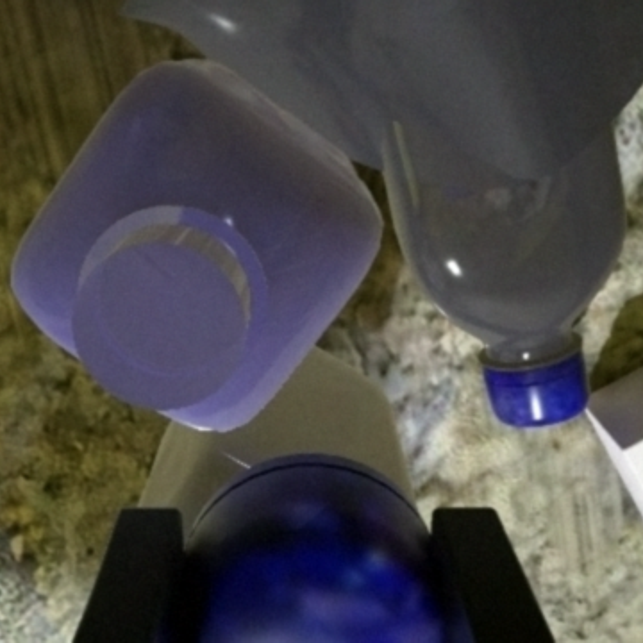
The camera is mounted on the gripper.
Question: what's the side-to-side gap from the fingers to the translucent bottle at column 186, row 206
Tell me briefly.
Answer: Estimate: 2.0 centimetres left.

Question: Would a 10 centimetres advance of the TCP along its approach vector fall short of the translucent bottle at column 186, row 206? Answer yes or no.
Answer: No

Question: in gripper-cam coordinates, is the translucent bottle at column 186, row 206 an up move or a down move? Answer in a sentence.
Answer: Shift up.

